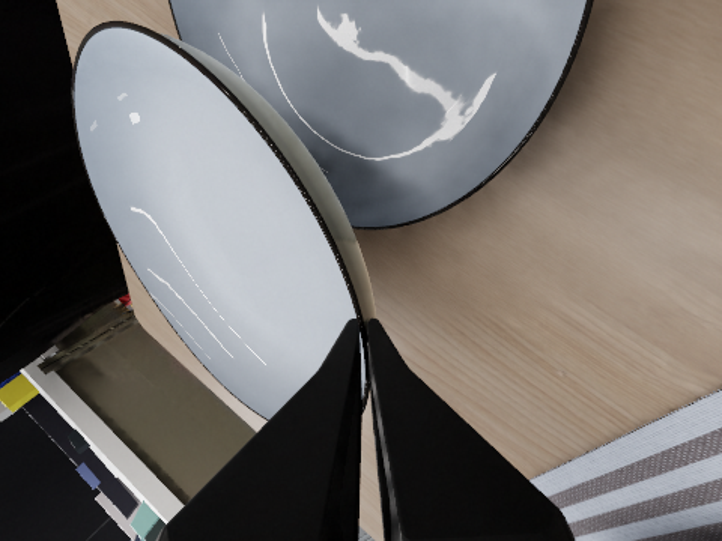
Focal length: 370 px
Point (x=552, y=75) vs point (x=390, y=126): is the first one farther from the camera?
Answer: No
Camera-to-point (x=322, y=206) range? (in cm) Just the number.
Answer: 9.7
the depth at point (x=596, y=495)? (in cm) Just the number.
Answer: 22.0
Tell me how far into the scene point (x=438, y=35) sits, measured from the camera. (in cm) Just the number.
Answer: 14.2
